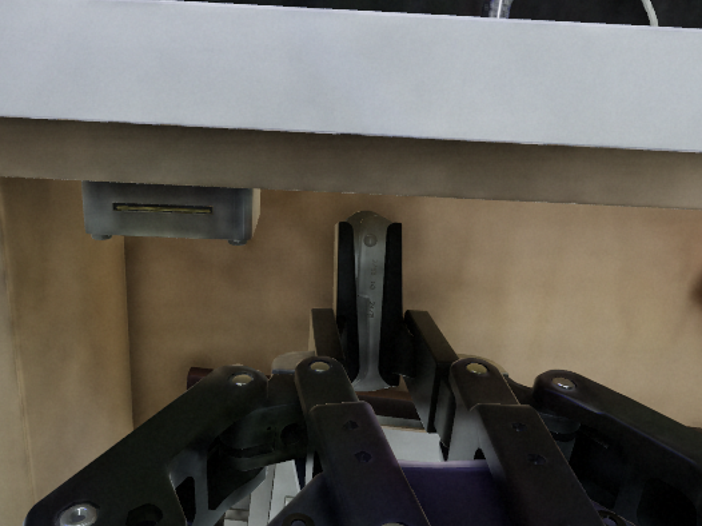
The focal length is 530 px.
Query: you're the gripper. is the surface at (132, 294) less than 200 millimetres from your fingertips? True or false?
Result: true
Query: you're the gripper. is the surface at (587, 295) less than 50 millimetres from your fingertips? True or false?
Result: false
